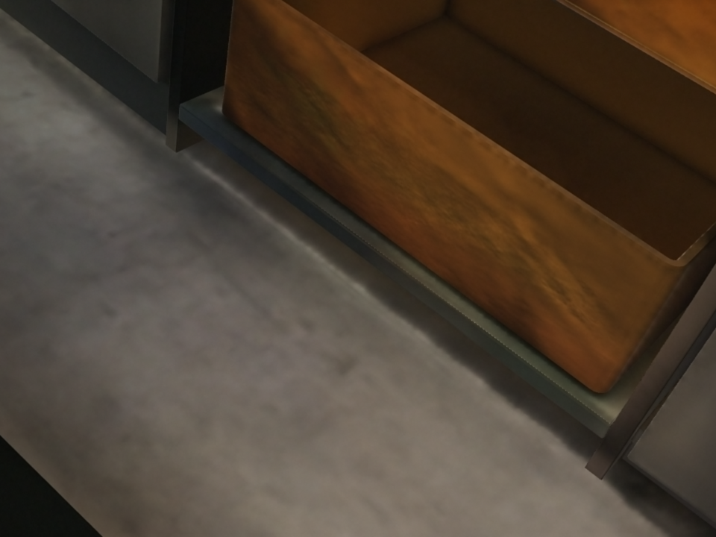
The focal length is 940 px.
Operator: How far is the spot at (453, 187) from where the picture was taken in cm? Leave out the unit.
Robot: 48.7
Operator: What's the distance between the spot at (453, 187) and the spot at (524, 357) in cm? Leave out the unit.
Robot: 9.9
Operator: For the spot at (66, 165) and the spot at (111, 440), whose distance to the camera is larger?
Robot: spot at (66, 165)
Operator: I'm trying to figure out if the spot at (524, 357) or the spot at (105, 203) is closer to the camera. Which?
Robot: spot at (524, 357)
